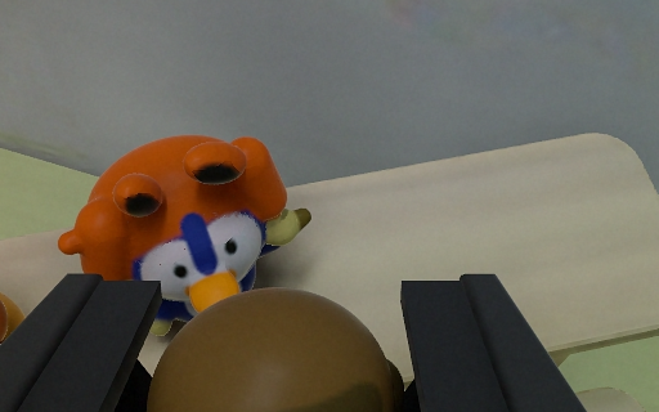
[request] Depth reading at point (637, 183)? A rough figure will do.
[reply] 17 cm.
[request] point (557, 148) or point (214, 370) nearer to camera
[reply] Point (214, 370).
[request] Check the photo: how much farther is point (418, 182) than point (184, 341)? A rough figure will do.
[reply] 10 cm.
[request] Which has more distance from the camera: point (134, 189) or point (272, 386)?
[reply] Point (134, 189).
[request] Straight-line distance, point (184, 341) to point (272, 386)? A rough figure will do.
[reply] 1 cm.
